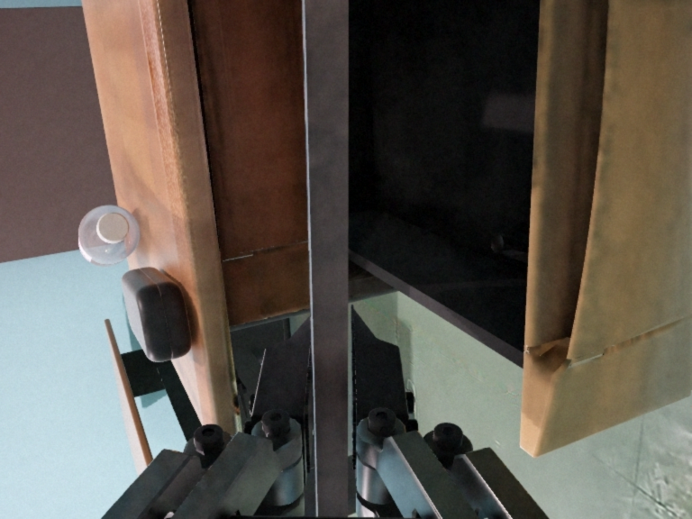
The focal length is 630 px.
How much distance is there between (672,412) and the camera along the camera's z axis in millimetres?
983

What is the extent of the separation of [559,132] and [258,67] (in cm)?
24.1

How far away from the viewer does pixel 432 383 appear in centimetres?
166.1

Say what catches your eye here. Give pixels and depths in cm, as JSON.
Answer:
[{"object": "black glasses case", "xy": [152, 323], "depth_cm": 48.6}]

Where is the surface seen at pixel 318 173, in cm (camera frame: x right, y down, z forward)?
(-0.6, -1.8, 13.2)

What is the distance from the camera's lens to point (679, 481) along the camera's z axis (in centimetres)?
99.6

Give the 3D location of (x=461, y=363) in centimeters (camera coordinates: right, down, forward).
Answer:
(27.8, 25.0, 151.3)

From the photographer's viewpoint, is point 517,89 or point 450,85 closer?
point 517,89

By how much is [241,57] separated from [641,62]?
27.5 cm

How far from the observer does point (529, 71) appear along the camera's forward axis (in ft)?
1.508

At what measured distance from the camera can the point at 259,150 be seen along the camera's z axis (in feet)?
1.554

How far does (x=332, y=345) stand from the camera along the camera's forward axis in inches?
5.87

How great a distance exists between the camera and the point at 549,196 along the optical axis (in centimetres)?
30.6

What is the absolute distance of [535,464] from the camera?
4.348ft

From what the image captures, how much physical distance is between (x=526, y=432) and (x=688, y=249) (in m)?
0.132

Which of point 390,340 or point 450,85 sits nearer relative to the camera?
point 450,85

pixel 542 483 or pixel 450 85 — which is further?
pixel 542 483

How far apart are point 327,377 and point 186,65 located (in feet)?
1.097
